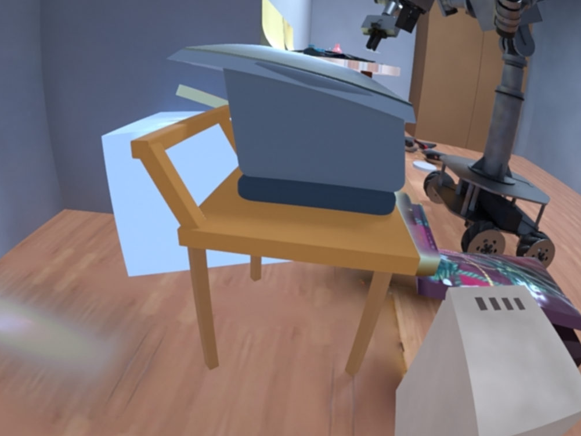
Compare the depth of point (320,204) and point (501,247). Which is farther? Point (501,247).
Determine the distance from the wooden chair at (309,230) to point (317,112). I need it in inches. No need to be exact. 9 in.
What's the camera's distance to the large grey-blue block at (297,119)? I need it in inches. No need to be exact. 22 in.
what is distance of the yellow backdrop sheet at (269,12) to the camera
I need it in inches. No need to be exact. 40 in.
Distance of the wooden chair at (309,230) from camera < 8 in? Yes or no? No.
